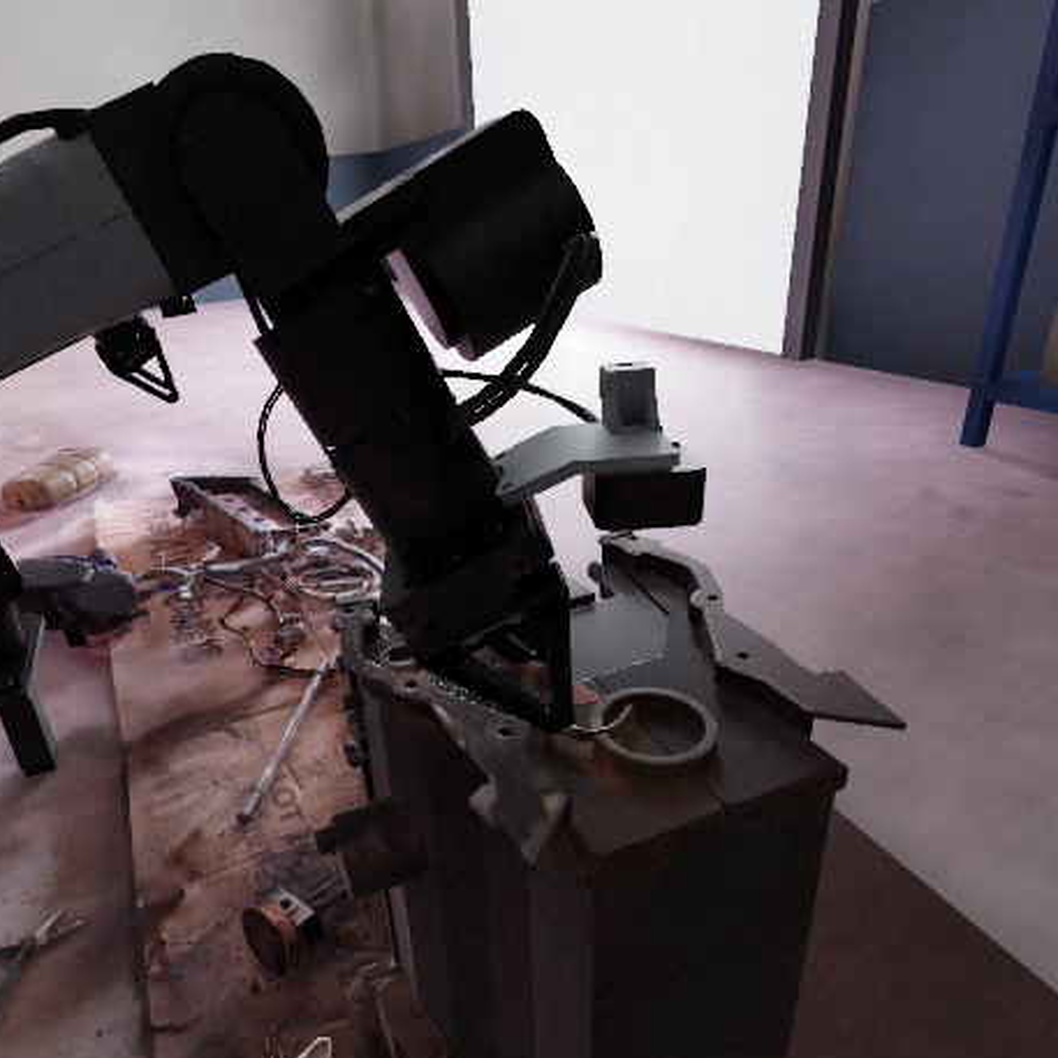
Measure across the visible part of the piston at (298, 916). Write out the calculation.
Physical size ≈ 7.0 cm
Edges: (273, 887), (321, 942)
Apparent size = √((321 - 273)² + (942 - 887)²) = 73 px
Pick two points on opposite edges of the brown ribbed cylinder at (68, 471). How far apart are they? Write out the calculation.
Physical size ≈ 32.1 cm
Edges: (6, 506), (106, 451)
Apparent size = √((106 - 6)² + (506 - 451)²) = 114 px
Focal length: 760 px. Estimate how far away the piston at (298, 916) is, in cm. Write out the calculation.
Distance = focal length × physical size / apparent size = 760 × 7.0 / 73 = 72.9 cm
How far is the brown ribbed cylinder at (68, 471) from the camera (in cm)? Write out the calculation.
Distance = focal length × physical size / apparent size = 760 × 32.1 / 114 = 214.0 cm
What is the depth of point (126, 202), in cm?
23.0
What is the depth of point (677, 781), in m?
0.342
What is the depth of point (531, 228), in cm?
26.8
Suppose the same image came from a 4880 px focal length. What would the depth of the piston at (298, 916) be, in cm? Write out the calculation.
Distance = focal length × physical size / apparent size = 4880 × 7.0 / 73 = 467.9 cm
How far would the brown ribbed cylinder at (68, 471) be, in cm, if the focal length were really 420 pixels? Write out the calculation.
Distance = focal length × physical size / apparent size = 420 × 32.1 / 114 = 118.3 cm
